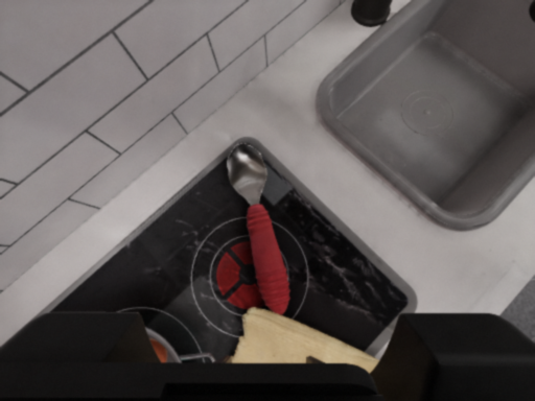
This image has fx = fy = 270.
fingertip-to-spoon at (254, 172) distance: 0.14 meters
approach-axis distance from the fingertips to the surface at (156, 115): 0.10 meters
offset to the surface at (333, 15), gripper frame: 0.06 meters right, then 0.22 meters up, then 0.20 meters forward
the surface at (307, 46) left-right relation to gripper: Right
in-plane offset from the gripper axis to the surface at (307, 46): 0.04 meters right, then 0.19 meters up
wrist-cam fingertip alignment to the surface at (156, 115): 0.08 meters left, then 0.13 meters up
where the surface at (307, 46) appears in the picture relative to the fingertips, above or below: Above
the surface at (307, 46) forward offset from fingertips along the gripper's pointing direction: 0.18 meters
